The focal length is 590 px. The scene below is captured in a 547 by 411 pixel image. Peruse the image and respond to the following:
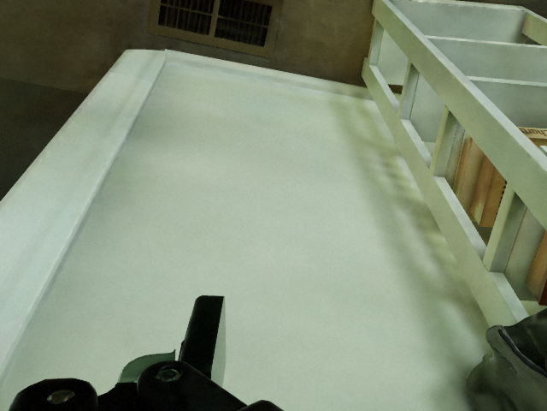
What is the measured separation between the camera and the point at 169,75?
4.052 ft

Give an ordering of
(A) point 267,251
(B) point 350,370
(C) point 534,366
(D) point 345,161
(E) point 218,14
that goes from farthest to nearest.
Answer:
(E) point 218,14
(D) point 345,161
(A) point 267,251
(B) point 350,370
(C) point 534,366

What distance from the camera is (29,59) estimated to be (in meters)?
1.344

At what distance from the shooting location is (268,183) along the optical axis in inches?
33.94

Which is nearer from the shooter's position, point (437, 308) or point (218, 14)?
point (437, 308)

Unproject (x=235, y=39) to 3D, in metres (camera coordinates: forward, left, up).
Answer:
(1.337, 0.086, 0.372)

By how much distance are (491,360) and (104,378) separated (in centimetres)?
33.5

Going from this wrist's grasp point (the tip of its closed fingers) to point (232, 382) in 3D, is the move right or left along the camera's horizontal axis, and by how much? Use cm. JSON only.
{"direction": "left", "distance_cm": 6.4}

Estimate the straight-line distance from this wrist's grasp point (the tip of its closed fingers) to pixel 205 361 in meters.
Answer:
0.067

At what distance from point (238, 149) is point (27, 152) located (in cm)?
73.4

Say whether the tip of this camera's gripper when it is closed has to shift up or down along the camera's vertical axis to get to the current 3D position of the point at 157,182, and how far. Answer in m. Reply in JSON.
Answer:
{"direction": "up", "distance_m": 0.064}

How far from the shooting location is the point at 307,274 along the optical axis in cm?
66.8

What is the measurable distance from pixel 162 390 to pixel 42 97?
55.50 inches

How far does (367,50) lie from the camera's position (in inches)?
53.64

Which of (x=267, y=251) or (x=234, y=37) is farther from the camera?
(x=234, y=37)

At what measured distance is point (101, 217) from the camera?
0.688 metres

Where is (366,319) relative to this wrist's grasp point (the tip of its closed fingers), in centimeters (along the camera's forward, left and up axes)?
(44.2, -6.6, -8.4)

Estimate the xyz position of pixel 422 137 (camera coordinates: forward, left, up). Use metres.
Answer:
(1.053, -0.264, 0.120)

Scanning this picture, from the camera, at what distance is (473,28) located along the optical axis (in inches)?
50.43

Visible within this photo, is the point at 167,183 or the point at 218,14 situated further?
the point at 218,14

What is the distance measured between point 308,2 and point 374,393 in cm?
99.7

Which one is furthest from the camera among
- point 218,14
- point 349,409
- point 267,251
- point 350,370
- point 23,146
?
point 23,146

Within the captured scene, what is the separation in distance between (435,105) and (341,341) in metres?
0.583

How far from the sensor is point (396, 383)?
21.16 inches

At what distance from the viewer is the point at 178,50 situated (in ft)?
4.419

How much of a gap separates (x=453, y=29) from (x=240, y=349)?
994 millimetres

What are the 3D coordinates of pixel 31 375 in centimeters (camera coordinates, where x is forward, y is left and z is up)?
(46.1, 18.8, -13.2)
